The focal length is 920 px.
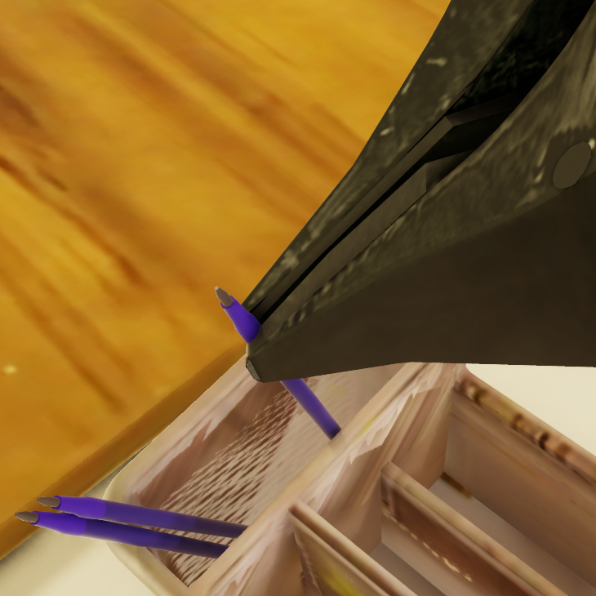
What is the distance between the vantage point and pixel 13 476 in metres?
0.29

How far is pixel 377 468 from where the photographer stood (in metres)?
0.24

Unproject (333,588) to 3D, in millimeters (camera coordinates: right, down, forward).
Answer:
(9, 73, 227)

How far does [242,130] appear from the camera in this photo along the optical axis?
38.4 cm

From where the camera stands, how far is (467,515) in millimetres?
286

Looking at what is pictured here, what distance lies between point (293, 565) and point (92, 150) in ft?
0.70

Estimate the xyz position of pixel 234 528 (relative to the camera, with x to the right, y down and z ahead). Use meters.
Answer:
(-0.017, 0.061, 0.241)

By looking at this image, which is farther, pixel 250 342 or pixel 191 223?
pixel 191 223

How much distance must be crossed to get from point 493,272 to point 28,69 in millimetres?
330

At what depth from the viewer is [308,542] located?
21.5 centimetres

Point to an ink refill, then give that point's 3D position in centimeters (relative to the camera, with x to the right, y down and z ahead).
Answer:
(184,524), at (-2.7, 5.3, 21.6)

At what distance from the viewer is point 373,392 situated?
0.955 feet

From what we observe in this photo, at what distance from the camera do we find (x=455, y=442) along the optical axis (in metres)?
0.27

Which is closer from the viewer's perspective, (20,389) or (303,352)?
(303,352)

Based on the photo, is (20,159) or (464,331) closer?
(464,331)

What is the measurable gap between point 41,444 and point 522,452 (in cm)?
15.3

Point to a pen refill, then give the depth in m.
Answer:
(73, 522), 0.179 m

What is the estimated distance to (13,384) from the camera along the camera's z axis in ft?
1.03

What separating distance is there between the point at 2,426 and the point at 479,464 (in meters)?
0.15
